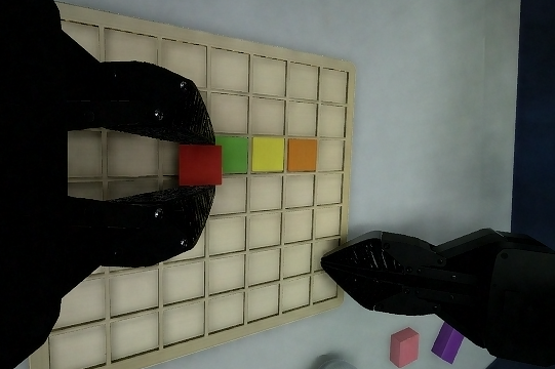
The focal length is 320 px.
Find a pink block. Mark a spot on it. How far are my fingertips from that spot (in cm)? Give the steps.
Where the fingertips would meet: at (208, 165), depth ≈ 20.0 cm
Pink block: at (405, 354), depth ≈ 33.6 cm
Ahead = object depth - fingertip depth = 33.6 - 20.0 = 13.6 cm
Right of the fingertips ≈ 16.1 cm
Down from the fingertips ≈ 20.1 cm
Total distance = sqrt(ahead^2 + right^2 + down^2) = sqrt(13.6^2 + 16.1^2 + 20.1^2) = 29.1 cm
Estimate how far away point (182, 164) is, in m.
0.19
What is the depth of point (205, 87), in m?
0.21
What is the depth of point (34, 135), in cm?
6.2
